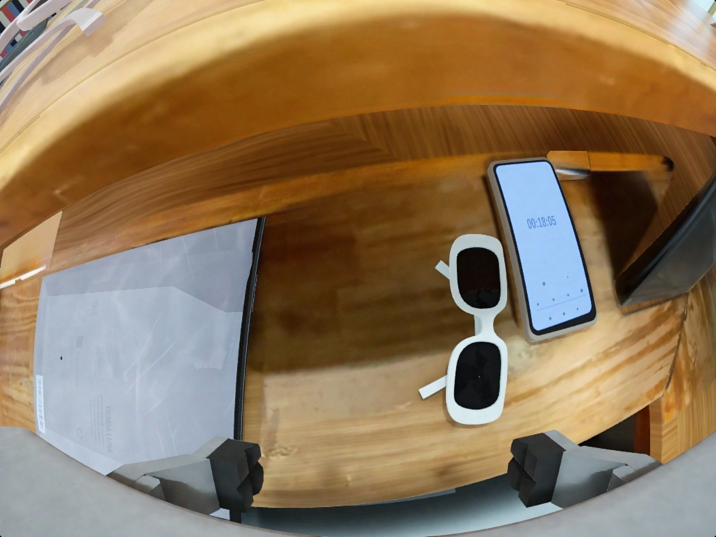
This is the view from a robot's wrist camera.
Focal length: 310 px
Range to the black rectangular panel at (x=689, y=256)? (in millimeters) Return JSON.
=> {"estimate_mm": 182}
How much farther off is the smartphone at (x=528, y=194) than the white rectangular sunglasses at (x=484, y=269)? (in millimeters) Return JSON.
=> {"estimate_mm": 38}
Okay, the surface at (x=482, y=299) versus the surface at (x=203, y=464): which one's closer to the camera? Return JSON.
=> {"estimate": "surface at (x=203, y=464)"}
